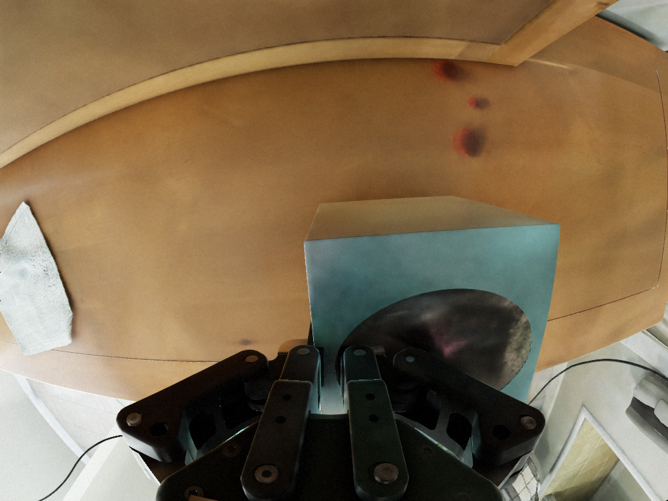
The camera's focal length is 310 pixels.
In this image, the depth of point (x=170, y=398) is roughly 7.8 centimeters.
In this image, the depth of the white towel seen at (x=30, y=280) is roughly 29.4 centimeters.
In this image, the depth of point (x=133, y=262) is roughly 29.5 centimeters.
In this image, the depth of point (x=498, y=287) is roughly 11.2 centimeters.
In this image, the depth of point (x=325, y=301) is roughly 11.3 centimeters.
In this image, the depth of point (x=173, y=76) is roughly 21.7 centimeters.
